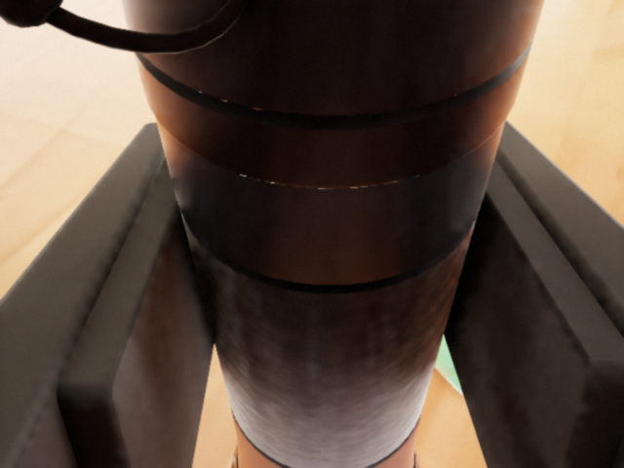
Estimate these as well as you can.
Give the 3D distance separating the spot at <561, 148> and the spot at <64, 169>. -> Best guess: 248 mm.
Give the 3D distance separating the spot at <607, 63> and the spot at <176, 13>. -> Best guess: 366 mm.
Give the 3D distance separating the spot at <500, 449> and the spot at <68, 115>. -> Best guess: 337 mm.
